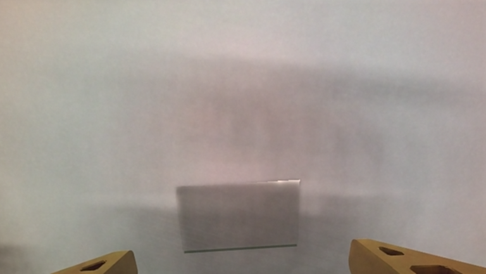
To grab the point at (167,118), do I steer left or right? left
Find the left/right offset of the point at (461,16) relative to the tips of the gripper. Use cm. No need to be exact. 9cm to the right
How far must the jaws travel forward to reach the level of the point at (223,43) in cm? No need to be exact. 4cm
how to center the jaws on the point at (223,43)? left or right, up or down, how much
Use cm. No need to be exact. 1cm to the left; 7cm up
